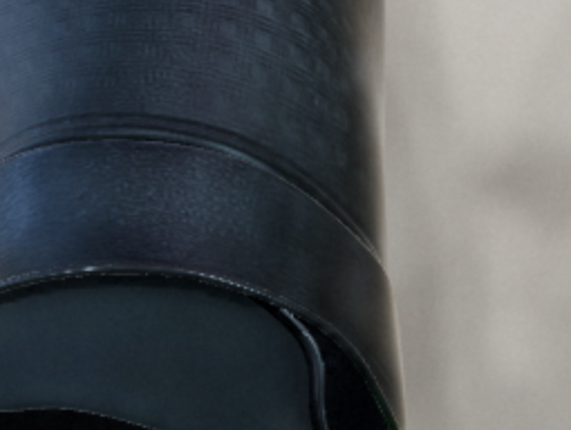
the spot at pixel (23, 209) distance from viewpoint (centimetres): 13
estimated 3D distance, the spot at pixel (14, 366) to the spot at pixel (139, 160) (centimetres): 3
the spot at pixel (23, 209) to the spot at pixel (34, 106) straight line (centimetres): 2
